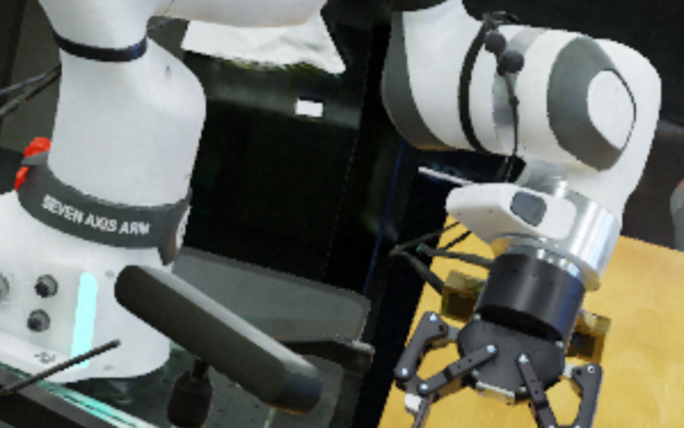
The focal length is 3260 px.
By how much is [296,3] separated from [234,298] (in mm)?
452

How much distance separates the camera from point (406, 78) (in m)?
2.419

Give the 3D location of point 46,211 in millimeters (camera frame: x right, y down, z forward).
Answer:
(-225, -2, 2487)

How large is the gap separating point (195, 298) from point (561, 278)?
1.718 feet

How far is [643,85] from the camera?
2462 mm

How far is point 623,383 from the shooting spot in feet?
9.068

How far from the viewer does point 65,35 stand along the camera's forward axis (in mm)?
2438

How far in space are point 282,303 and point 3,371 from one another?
33.60 inches

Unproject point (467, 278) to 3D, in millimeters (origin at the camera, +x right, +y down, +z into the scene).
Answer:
(97, 49, 2514)

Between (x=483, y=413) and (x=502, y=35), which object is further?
(x=483, y=413)

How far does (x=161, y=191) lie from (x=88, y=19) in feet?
0.500

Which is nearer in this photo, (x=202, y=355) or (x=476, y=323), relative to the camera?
(x=202, y=355)

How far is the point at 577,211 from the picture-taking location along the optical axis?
2415mm

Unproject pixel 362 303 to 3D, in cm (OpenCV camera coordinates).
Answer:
(1.8, 7.9, 287.8)

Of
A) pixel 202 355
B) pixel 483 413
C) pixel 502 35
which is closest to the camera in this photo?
pixel 202 355

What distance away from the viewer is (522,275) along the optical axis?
240.3 cm

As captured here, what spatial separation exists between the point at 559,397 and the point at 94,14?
0.558 meters

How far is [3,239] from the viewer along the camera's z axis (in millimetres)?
2502

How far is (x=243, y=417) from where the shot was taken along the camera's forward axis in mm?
2588

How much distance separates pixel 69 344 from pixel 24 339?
38 mm

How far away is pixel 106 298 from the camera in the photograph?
2.490 metres

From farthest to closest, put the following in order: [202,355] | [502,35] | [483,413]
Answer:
1. [483,413]
2. [502,35]
3. [202,355]
